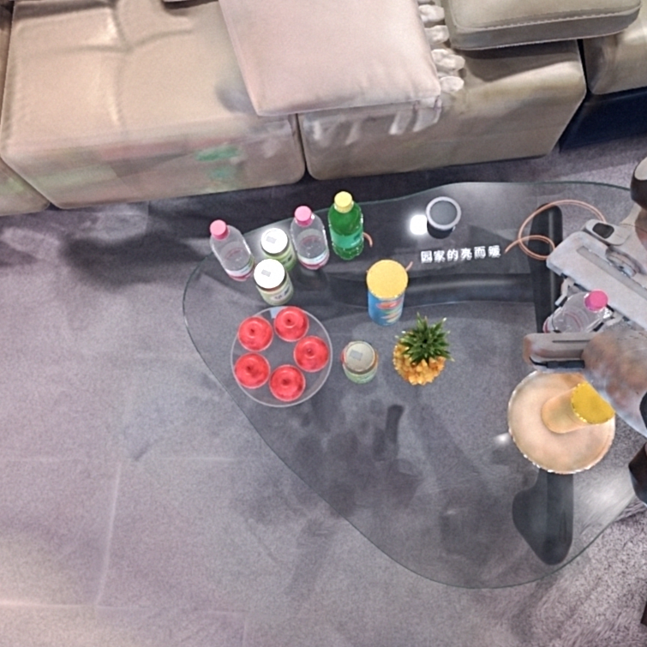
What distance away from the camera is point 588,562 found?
146.4cm

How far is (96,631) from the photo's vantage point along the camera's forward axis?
151.5cm

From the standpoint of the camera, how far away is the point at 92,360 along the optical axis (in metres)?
1.69

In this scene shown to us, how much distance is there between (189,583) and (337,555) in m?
0.38

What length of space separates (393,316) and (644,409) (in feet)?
2.02

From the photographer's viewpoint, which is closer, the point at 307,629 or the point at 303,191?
the point at 307,629

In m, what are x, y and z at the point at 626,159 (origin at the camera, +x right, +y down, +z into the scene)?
(0.846, -0.457, 1.706)

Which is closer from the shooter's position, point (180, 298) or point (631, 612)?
point (631, 612)

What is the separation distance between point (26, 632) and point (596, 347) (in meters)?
1.52

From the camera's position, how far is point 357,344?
1.14m

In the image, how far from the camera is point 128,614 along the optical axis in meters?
1.52

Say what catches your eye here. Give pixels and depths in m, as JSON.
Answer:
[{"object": "red apple", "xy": [257, 331], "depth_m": 1.204}, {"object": "green soda bottle", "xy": [343, 240], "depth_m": 1.184}, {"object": "water bottle", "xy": [221, 240], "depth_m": 1.115}, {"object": "green can", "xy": [356, 362], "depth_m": 1.129}, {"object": "blue canister", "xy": [383, 296], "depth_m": 1.065}]

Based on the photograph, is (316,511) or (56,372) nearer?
(316,511)

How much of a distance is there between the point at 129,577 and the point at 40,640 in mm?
264

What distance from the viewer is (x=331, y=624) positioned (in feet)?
4.84

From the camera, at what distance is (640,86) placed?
1.53 m

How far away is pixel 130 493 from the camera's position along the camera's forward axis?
1.59 meters

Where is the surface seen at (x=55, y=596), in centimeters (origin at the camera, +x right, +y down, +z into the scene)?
(-67.9, 69.2, 154.3)
